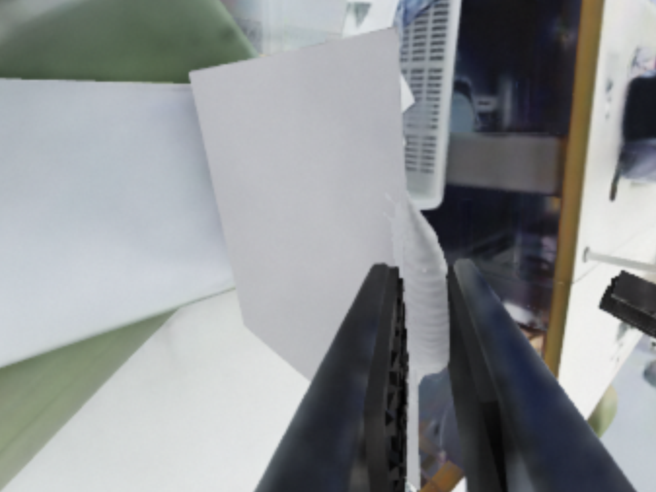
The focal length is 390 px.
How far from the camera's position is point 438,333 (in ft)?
0.248

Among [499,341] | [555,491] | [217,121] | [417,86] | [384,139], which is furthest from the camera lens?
[417,86]

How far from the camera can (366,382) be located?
0.147ft

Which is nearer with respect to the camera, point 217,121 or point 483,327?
point 483,327

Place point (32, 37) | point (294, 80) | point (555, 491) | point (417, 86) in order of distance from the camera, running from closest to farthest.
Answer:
point (555, 491)
point (294, 80)
point (32, 37)
point (417, 86)

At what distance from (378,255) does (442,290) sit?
0.093 feet

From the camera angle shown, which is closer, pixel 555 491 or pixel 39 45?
pixel 555 491

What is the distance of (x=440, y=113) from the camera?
666 mm

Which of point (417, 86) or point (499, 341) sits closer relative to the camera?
point (499, 341)

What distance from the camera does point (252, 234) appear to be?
175mm

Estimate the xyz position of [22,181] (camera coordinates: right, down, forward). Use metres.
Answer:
(-0.120, -0.027, 0.212)

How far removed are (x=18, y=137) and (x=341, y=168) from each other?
165 mm

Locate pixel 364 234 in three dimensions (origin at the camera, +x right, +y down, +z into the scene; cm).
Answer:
(1.2, -0.3, 10.3)

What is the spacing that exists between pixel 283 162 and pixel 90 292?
14.9 centimetres

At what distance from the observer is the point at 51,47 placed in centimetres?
20.9

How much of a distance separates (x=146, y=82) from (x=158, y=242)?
0.080 metres

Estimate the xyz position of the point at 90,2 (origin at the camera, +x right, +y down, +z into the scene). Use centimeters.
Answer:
(-9.5, -10.6, 21.2)

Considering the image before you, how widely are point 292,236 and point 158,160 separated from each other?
12.5 cm

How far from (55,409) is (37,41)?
16.9cm

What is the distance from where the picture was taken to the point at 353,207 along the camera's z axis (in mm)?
104

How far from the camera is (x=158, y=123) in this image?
0.232 meters

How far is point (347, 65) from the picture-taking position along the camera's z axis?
0.087 m

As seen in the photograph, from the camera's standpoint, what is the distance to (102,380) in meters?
0.246
